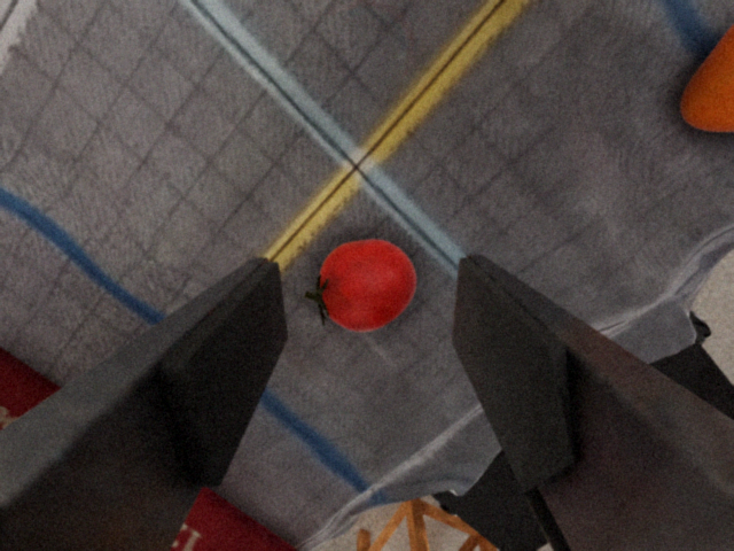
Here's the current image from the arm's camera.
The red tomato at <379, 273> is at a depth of eight centimetres.
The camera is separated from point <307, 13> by nine centimetres.
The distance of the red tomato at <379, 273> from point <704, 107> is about eleven centimetres.
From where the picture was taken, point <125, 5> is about nine centimetres away.
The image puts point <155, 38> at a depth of nine centimetres.
